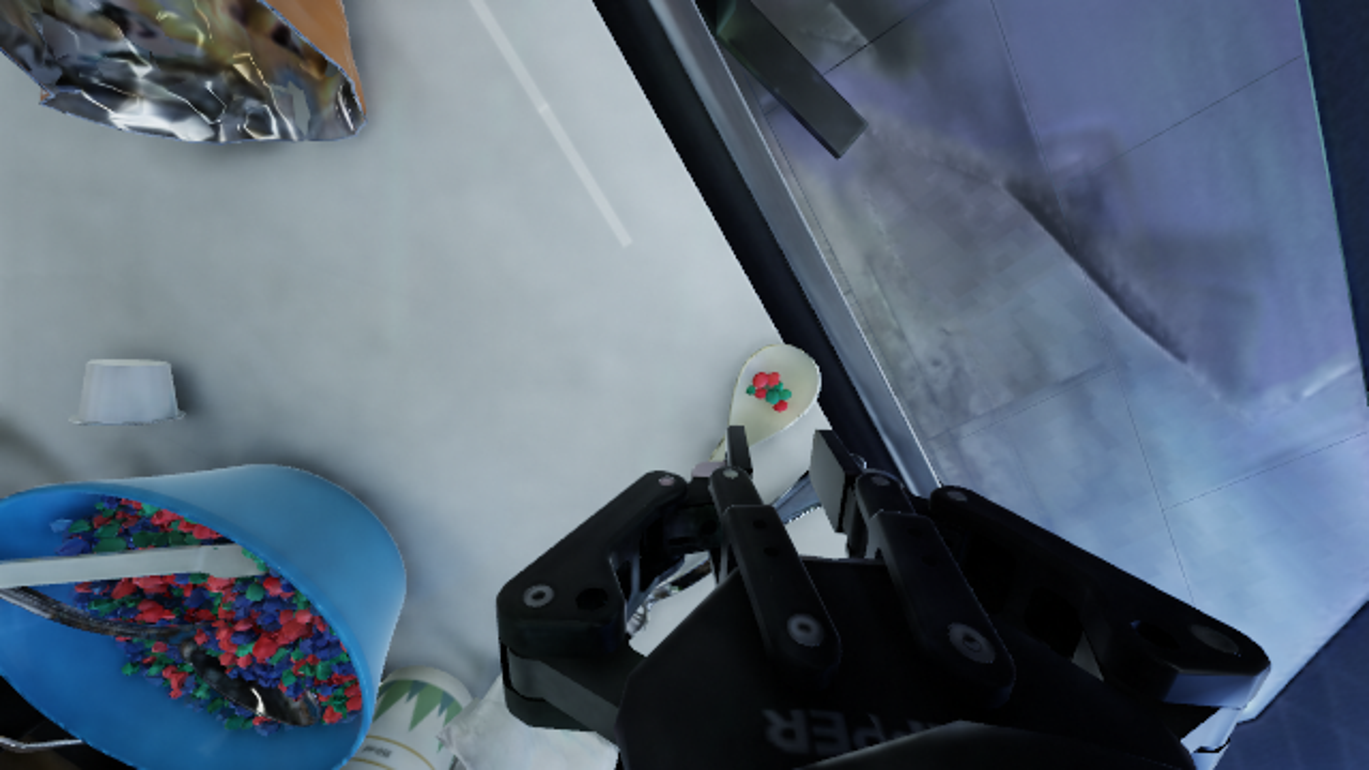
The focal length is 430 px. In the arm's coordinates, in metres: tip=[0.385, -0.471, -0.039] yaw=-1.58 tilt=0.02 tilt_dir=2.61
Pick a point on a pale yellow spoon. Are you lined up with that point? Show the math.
Pale yellow spoon: at (756, 418)
Spot straight below the gripper: (765, 419)
Offset right in the picture: about -0.005 m
Offset up in the picture: about 0.000 m
Picture right, in the arm's axes = (cos(yaw), sin(yaw)) = (cos(-1.58), sin(-1.58)) = (-0.009, -1.000)
Picture up, in the arm's axes = (-sin(yaw), cos(yaw)) = (1.000, -0.009)
Move = offset right * picture right + offset up * picture up = -0.005 * (-0.009, -1.000) + 0.000 * (1.000, -0.009) = (0.000, 0.005) m
Goal = tip + move = (0.385, -0.471) + (0.000, 0.005) = (0.385, -0.466) m
Distance to move = sqrt(0.000^2 + 0.005^2) = 0.005 m
Lined up (within 0.02 m)? 0.005 < 0.02, so yes
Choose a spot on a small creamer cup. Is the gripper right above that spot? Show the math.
Small creamer cup: at (114, 405)
Spot straight below the gripper: (765, 419)
Offset right in the picture: about -0.293 m
Offset up in the picture: about -0.002 m
Picture right, in the arm's axes = (cos(yaw), sin(yaw)) = (cos(-1.58), sin(-1.58)) = (-0.009, -1.000)
Picture up, in the arm's axes = (-sin(yaw), cos(yaw)) = (1.000, -0.009)
Move = offset right * picture right + offset up * picture up = -0.293 * (-0.009, -1.000) + (-0.002) * (1.000, -0.009) = (0.001, 0.293) m
Goal = tip + move = (0.385, -0.471) + (0.001, 0.293) = (0.386, -0.178) m
Distance to move = sqrt(0.001^2 + 0.293^2) = 0.293 m
Lined up (within 0.02 m)? 0.293 >= 0.02, so no
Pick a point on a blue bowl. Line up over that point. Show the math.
Blue bowl: at (362, 552)
Spot straight below the gripper: (765, 419)
Offset right in the picture: about -0.190 m
Offset up in the picture: about -0.072 m
Picture right, in the arm's axes = (cos(yaw), sin(yaw)) = (cos(-1.58), sin(-1.58)) = (-0.009, -1.000)
Picture up, in the arm's axes = (-sin(yaw), cos(yaw)) = (1.000, -0.009)
Move = offset right * picture right + offset up * picture up = -0.190 * (-0.009, -1.000) + (-0.072) * (1.000, -0.009) = (-0.070, 0.191) m
Goal = tip + move = (0.385, -0.471) + (-0.070, 0.191) = (0.315, -0.280) m
Distance to move = sqrt((-0.070)^2 + 0.191^2) = 0.203 m
Lined up before moving (within 0.02 m)? 0.203 >= 0.02, so no
